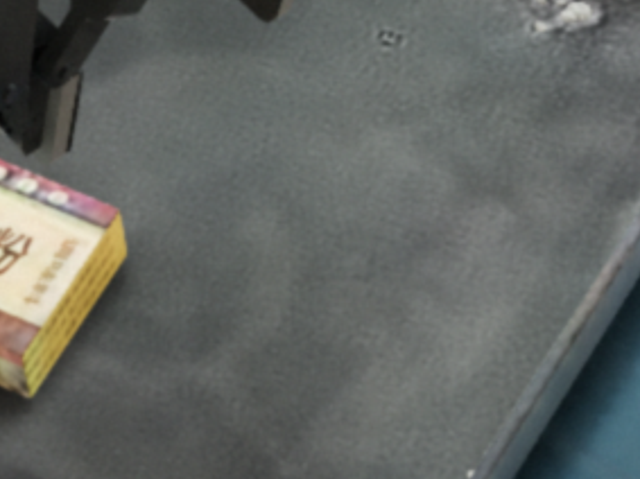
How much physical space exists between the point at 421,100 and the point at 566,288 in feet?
0.280

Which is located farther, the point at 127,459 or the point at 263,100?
the point at 263,100

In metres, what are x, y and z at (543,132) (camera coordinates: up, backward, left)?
(0.033, -0.829, -0.068)

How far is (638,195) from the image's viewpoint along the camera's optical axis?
811 millimetres

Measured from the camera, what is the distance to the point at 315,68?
852 mm

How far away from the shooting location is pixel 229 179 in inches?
32.53

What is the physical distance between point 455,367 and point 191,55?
14.7 centimetres

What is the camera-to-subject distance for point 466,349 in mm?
781

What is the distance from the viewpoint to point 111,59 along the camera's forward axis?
2.816 ft

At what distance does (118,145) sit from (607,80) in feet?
0.498

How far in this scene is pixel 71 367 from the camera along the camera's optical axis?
786 mm

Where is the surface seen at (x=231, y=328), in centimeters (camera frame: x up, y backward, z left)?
(-2.6, -79.2, 2.6)

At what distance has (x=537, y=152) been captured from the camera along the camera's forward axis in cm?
82.5

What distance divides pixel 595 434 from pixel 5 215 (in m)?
0.181

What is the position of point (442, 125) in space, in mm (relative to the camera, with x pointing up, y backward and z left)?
(35, -834, -37)

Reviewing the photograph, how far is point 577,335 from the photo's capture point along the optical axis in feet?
2.442

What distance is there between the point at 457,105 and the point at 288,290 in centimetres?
8.6

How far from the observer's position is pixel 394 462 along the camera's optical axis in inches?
29.87
